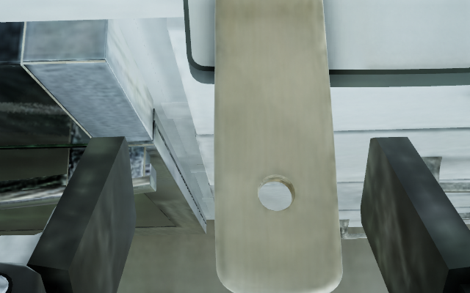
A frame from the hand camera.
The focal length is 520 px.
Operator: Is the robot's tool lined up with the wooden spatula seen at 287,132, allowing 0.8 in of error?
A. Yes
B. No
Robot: A
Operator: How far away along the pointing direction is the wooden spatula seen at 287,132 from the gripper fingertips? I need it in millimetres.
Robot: 11 mm
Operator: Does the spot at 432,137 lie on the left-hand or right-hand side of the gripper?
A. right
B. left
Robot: A
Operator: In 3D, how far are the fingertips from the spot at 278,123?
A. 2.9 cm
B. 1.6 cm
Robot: B
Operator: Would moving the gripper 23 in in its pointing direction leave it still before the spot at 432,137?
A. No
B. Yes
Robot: A
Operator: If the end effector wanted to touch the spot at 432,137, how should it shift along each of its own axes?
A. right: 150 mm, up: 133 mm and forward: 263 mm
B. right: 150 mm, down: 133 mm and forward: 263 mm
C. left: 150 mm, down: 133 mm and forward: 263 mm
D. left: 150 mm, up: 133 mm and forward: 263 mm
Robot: B
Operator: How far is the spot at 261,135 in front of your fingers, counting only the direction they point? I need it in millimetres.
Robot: 11 mm
